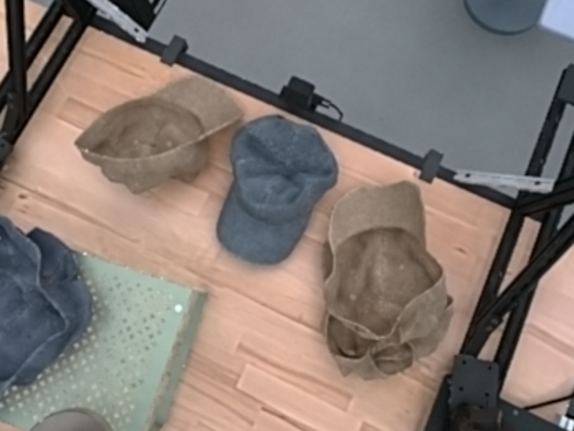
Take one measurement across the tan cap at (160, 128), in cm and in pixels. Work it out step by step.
Actual span: about 17.3 cm
Endpoints: (128, 100), (202, 166)
Span in the image = sqrt((202 - 128)^2 + (166 - 100)^2) = 99 px
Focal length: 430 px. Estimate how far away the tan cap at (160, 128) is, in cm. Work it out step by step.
Depth = focal length * actual span / span in the image = 430 * 17.3 / 99 = 75.1 cm
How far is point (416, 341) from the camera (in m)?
0.669
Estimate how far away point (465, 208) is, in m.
0.755
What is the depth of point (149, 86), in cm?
79.5
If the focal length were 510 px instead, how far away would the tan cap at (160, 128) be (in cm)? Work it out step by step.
Depth = focal length * actual span / span in the image = 510 * 17.3 / 99 = 89.1 cm
